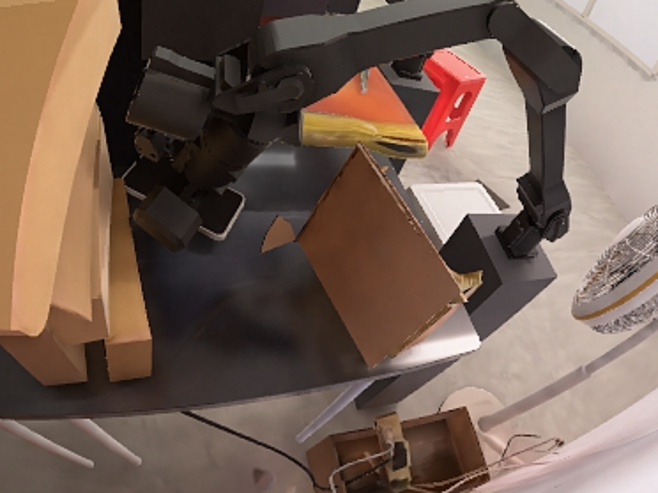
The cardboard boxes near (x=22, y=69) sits 134 millimetres from the camera.
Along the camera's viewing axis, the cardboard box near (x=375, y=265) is 359 millimetres out.
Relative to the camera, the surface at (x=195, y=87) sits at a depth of 283 millimetres.
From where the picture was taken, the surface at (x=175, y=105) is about 277 millimetres away.
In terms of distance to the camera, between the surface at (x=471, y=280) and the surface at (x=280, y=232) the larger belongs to the surface at (x=280, y=232).
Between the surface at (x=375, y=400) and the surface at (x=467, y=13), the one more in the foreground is the surface at (x=467, y=13).
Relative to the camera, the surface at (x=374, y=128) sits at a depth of 513 millimetres.
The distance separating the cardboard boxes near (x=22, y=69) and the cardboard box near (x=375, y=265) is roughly 307 millimetres.
